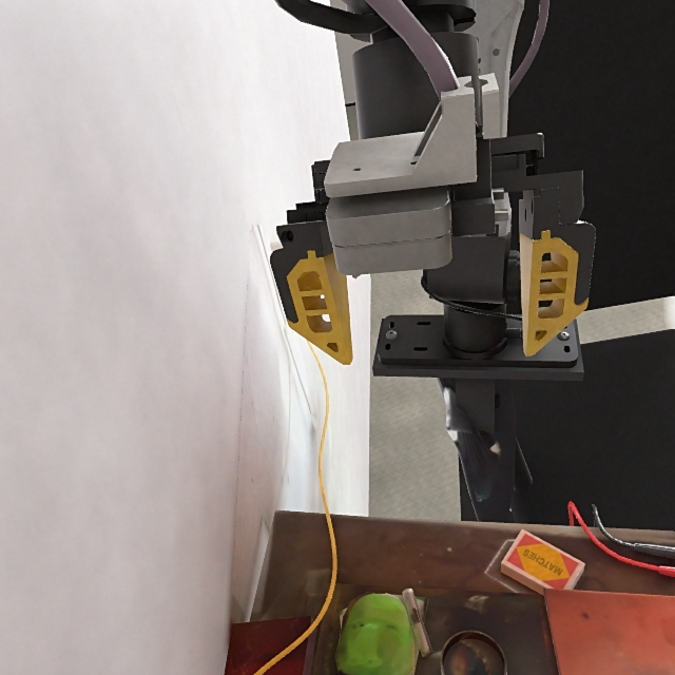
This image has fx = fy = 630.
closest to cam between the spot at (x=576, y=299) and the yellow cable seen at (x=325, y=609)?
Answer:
spot at (x=576, y=299)
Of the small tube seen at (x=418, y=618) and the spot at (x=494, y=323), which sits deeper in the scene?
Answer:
spot at (x=494, y=323)
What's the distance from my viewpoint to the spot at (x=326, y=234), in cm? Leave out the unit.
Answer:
29.6
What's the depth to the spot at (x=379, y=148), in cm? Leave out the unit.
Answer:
23.5
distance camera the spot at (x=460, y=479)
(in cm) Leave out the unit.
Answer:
80.5
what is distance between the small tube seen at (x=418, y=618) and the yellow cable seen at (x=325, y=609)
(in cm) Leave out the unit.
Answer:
6.6
